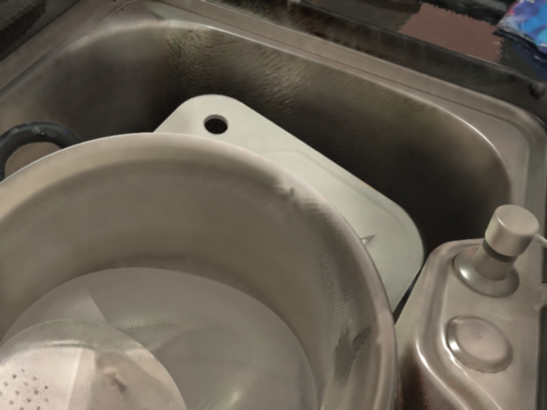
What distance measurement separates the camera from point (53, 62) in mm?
566

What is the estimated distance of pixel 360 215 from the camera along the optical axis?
61.5cm

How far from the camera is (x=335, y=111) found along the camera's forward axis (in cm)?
66.4

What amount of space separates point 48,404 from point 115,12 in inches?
13.43

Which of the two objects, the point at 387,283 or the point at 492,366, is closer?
the point at 492,366

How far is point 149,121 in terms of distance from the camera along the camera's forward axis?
70.8 cm

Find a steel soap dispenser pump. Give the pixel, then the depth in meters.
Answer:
(476, 263), 0.462 meters

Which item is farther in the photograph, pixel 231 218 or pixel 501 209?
pixel 231 218

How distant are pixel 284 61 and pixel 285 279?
22.3cm

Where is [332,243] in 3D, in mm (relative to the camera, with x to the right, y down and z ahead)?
(36, 24, 458)

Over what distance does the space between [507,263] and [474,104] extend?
0.738 ft

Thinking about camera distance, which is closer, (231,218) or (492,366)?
(492,366)

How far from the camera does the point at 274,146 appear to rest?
63.7cm

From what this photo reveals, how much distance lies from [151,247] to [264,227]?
99 millimetres

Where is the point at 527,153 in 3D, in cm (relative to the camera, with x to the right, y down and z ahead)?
(20.5, -4.2, 60.0)

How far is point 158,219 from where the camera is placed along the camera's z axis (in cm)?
51.8

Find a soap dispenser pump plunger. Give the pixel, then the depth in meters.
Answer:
(512, 240), 0.435 meters

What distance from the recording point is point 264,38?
654 mm

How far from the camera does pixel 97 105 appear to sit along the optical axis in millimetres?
656
